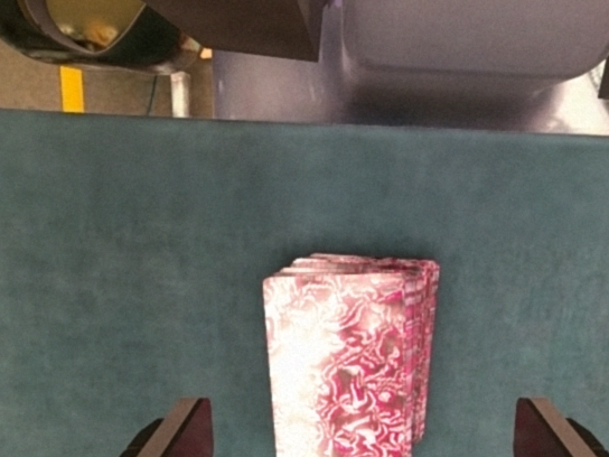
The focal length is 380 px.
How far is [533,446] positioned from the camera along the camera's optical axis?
0.089 meters

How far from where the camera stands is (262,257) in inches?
7.00

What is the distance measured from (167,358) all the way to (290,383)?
0.217 ft

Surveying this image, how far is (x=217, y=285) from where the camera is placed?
0.183 meters

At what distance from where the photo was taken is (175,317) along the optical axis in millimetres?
188

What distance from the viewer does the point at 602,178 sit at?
6.00 inches

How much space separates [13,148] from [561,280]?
251 millimetres

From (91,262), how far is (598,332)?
239 millimetres

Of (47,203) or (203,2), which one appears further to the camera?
(203,2)

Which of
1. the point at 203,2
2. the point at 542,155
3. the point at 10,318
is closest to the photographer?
the point at 542,155

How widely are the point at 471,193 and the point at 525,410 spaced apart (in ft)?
0.309

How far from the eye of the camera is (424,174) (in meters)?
0.162

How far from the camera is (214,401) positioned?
0.194 m

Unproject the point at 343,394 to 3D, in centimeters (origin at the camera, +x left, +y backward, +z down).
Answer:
(-1.7, -16.2, 7.1)

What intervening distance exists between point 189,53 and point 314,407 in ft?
2.141

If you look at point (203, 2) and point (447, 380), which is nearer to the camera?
point (447, 380)

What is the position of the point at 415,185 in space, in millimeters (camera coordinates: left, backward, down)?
(-50, -163, -19)

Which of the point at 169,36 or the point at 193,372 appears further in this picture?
the point at 169,36

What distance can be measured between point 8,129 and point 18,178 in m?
0.021

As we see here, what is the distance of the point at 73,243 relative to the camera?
0.187 meters

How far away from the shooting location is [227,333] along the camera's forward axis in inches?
7.35

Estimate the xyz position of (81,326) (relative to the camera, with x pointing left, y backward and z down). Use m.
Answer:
(0.103, -0.195, 0.046)

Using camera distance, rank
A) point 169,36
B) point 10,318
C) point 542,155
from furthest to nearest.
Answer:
point 169,36 > point 10,318 > point 542,155
